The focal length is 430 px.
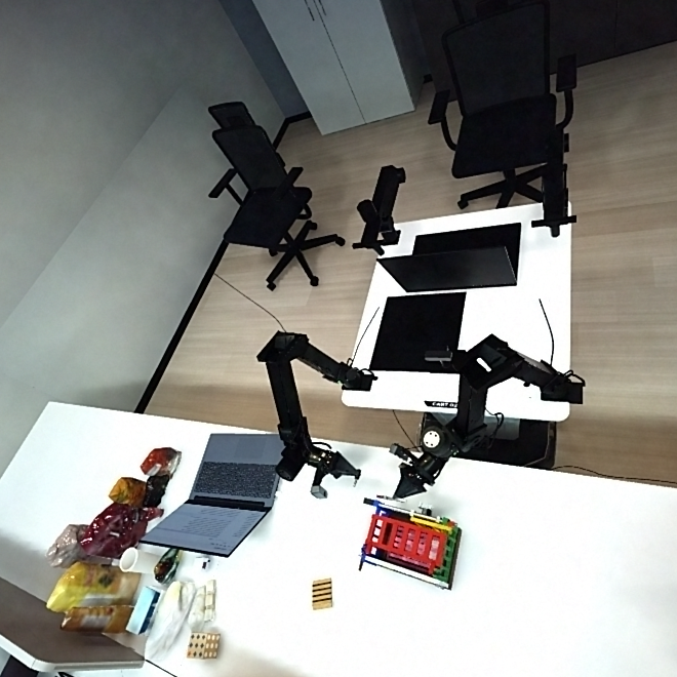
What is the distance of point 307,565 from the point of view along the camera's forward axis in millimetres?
1190

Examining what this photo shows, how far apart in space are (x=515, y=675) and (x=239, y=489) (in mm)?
893

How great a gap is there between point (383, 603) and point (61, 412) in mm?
1816

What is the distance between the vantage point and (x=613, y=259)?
2.104 metres

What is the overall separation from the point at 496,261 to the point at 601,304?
3.650 ft

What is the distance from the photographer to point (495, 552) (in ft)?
3.305

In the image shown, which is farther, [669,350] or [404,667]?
[669,350]

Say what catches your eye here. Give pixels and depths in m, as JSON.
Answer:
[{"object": "white bag", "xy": [166, 635], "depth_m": 1.217}, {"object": "black panel", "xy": [437, 257], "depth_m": 1.261}, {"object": "mat", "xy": [416, 315], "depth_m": 1.480}]

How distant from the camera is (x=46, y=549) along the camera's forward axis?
5.459 feet

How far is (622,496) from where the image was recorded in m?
0.956

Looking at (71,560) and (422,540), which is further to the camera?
(71,560)

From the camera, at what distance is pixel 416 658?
96.5 centimetres

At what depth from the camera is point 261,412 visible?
101.13 inches

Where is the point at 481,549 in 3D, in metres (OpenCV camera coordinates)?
(0.346, 0.509, 1.024)

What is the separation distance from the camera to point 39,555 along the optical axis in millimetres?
1663

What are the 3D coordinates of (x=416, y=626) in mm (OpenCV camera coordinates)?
(185, 675, 998)

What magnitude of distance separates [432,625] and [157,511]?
3.183 ft

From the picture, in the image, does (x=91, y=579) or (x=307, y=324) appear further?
(x=307, y=324)
